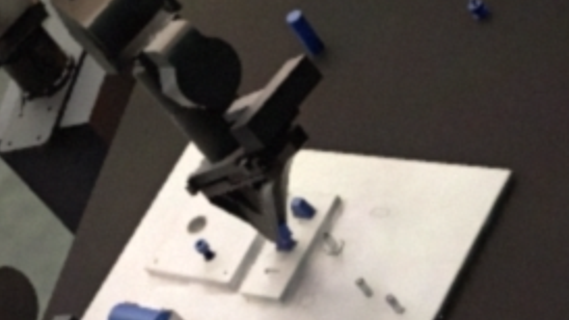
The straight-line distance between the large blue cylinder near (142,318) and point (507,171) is 0.35 meters.
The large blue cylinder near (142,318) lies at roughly 1.74 meters from the camera.
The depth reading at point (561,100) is 1.71 meters.
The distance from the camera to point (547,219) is 1.63 meters.
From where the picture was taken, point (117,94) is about 2.11 meters away.
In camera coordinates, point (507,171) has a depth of 1.68 meters.
